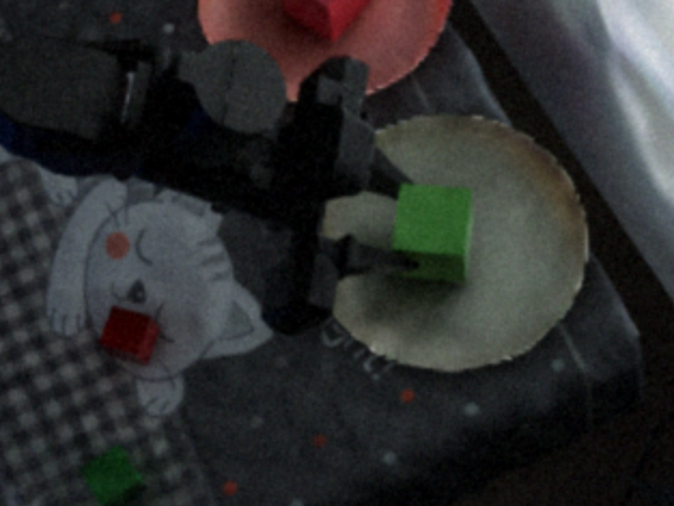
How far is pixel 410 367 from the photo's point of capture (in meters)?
0.844

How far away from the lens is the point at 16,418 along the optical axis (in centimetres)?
87.9

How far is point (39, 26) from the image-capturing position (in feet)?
3.287

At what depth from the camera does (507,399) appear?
85.7cm

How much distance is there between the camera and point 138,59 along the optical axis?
2.529 ft

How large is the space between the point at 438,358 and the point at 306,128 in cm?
19.4

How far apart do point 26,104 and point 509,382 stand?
1.220 ft

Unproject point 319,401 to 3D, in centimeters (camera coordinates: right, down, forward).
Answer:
(-1.2, 10.4, 86.7)

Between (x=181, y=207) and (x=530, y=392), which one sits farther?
(x=181, y=207)

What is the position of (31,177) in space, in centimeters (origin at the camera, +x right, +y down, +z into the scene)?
(-23.3, -5.7, 95.2)

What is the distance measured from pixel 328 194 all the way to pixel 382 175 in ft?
0.287

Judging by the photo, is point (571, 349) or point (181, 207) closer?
point (571, 349)

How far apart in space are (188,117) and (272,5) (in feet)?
0.982

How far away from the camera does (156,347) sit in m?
0.894

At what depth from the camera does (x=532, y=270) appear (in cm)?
88.9

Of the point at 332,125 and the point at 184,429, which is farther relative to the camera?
the point at 184,429

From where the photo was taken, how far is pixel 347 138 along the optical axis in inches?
29.97
